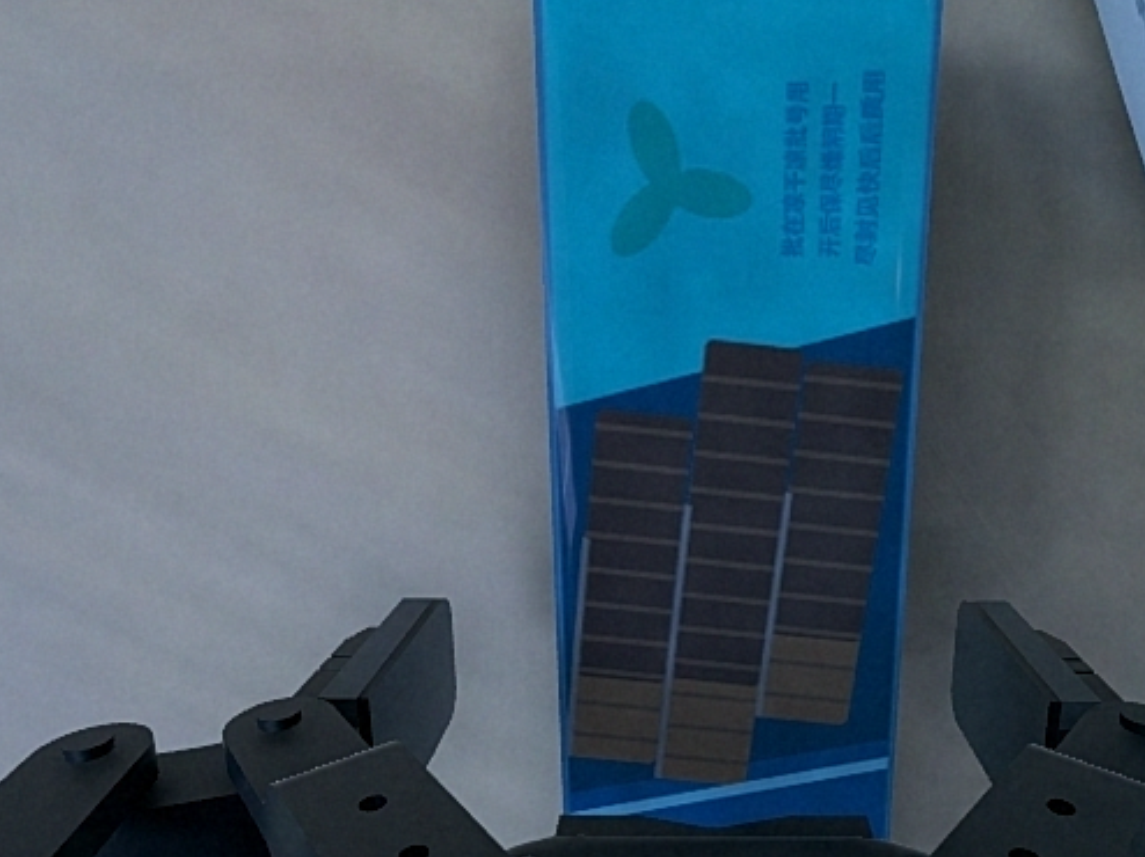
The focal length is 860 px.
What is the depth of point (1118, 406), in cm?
16.6
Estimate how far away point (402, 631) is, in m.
0.13
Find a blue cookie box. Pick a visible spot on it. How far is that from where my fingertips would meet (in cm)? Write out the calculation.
Where the fingertips would meet: pixel (703, 637), depth ≈ 15.3 cm
Blue cookie box: pixel (673, 427), depth ≈ 12.4 cm
Forward = object depth - fingertip depth = 12.4 - 15.3 = -2.9 cm
Right of the fingertips ≈ -0.5 cm
Down from the fingertips ≈ -3.6 cm
Distance = √(forward² + right² + down²) = √((-2.9)² + (-0.5)² + (-3.6)²) = 4.6 cm
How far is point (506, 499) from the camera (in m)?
0.17
